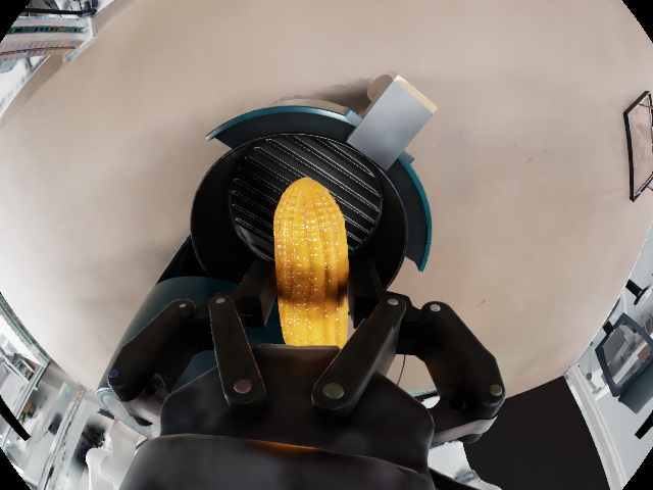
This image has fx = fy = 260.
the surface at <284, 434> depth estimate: 5.6 cm
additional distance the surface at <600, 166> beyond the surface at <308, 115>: 11.2 cm
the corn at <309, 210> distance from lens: 12.3 cm
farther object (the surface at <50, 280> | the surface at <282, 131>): The surface at <50, 280>
